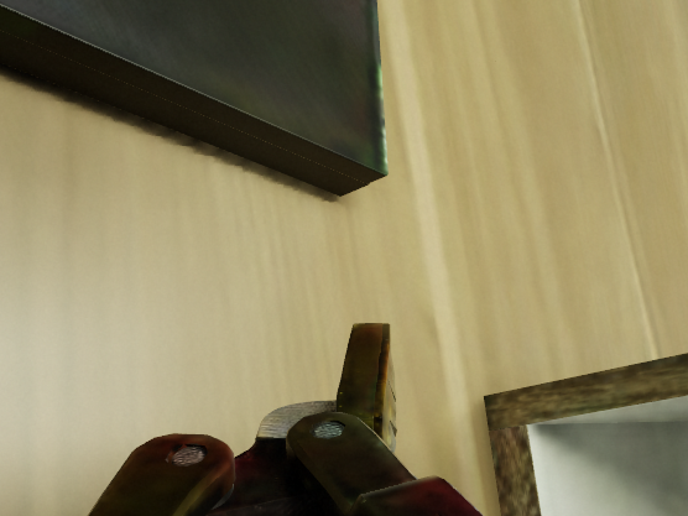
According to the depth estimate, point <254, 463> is 124 mm from the camera.
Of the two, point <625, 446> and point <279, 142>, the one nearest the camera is point <279, 142>.
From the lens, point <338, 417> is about 125 mm away.
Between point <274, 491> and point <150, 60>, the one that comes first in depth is point <274, 491>.
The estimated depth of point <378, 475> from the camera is 110 mm.
